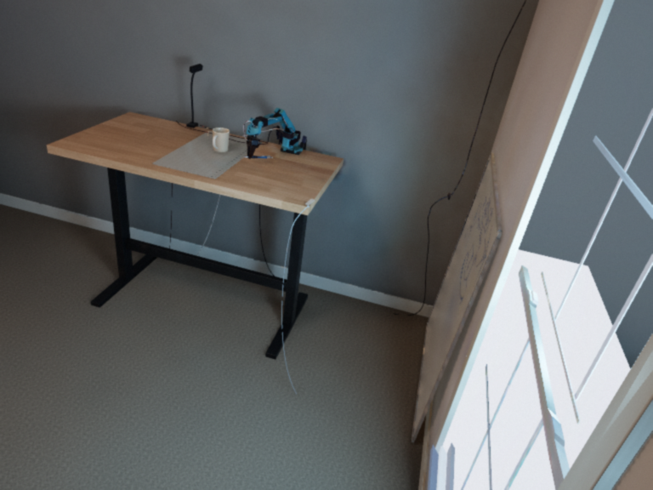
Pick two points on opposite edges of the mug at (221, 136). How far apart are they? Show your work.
Actual span ≈ 12.3 cm
Edge pixels: (221, 127), (221, 152)
Apparent span = 152 − 127 = 25 px
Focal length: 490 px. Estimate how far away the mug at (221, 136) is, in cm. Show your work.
Distance from the camera = focal length × actual span / apparent span = 490 × 12.3 / 25 = 241.1 cm
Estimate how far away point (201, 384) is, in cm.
226.7
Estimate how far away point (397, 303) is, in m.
2.954
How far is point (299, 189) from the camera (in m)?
2.115
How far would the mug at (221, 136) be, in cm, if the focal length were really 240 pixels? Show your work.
Distance from the camera = focal length × actual span / apparent span = 240 × 12.3 / 25 = 118.1 cm
